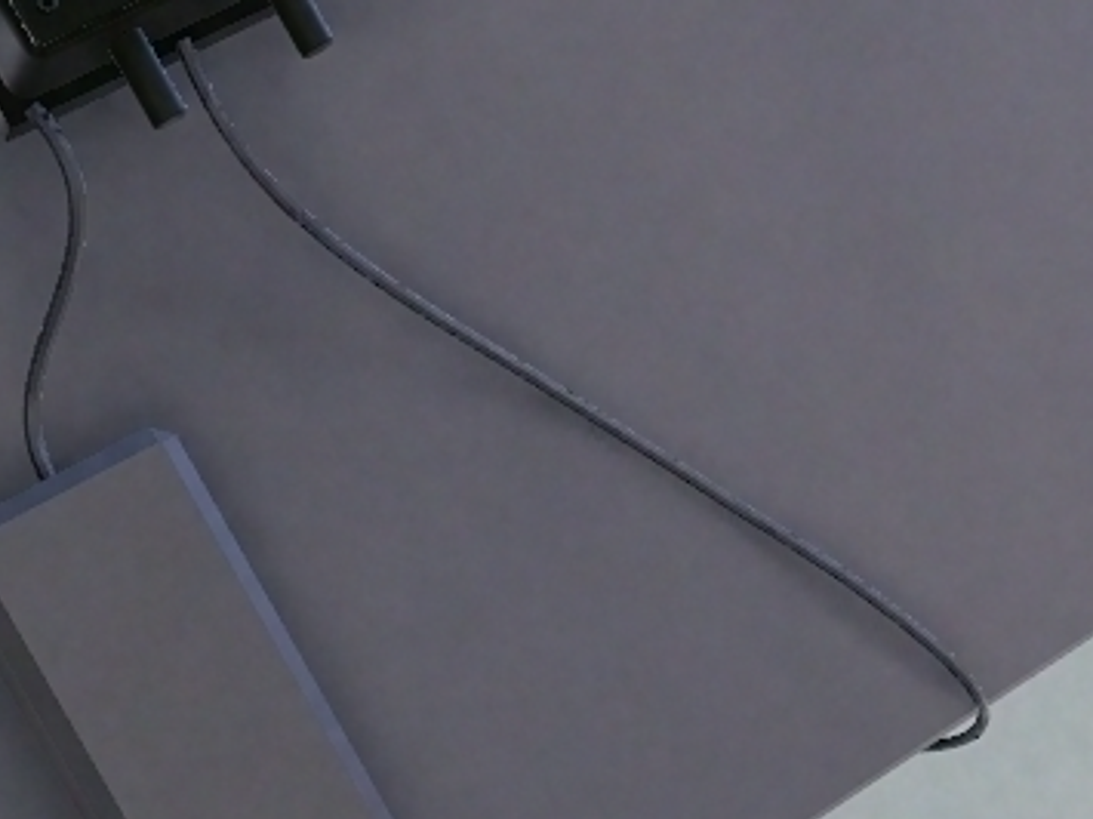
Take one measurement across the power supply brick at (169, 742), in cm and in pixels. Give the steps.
True span ≈ 6.5 cm
Edge pixels: (71, 799), (306, 665)
Span in the image = sqrt((306 - 71)^2 + (799 - 665)^2) = 271 px
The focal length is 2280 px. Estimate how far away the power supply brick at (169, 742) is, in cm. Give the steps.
Distance from the camera = focal length * true span / span in the image = 2280 * 6.5 / 271 = 54.7 cm
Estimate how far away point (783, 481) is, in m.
0.642
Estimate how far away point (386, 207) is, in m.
0.614
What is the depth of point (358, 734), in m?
0.593
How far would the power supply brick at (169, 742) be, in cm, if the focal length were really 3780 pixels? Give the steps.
Distance from the camera = focal length * true span / span in the image = 3780 * 6.5 / 271 = 90.7 cm
